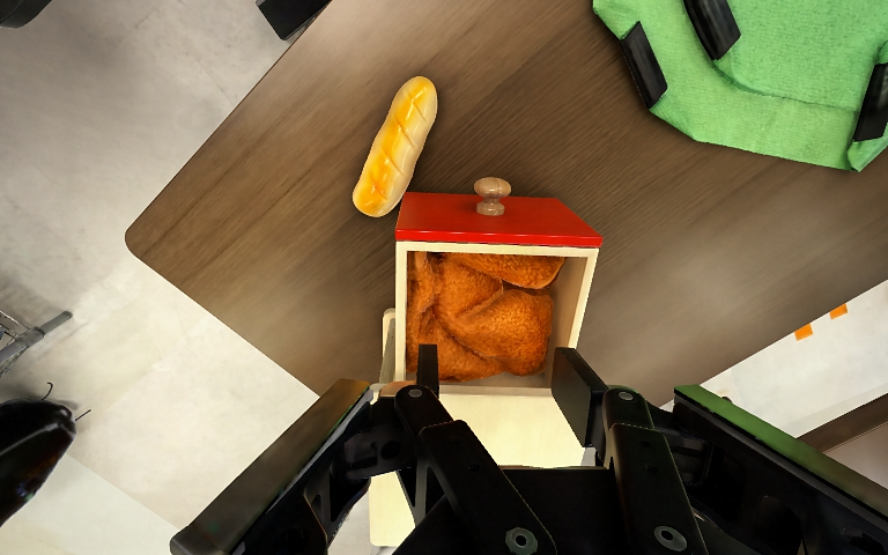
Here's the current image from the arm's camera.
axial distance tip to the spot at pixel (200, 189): 0.157 m.
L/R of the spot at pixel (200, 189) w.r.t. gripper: Left.
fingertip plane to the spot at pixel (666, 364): 0.188 m.
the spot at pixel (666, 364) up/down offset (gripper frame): Down by 0.097 m.
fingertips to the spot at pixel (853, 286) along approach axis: 0.169 m.
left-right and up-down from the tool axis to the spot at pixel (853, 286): Right by 0.344 m, down by 0.016 m.
